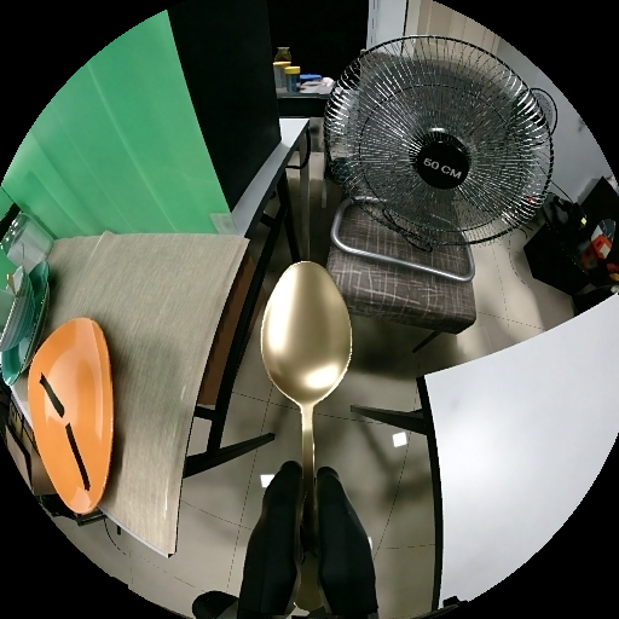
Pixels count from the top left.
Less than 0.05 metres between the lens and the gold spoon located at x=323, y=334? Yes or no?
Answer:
No
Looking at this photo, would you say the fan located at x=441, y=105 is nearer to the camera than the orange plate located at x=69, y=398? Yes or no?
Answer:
No
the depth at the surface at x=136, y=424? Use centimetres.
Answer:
15.3 centimetres
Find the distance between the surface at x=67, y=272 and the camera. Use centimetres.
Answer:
24.2 centimetres
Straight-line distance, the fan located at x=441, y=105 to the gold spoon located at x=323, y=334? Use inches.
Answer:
18.2 inches
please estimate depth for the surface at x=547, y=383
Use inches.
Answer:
5.9 inches
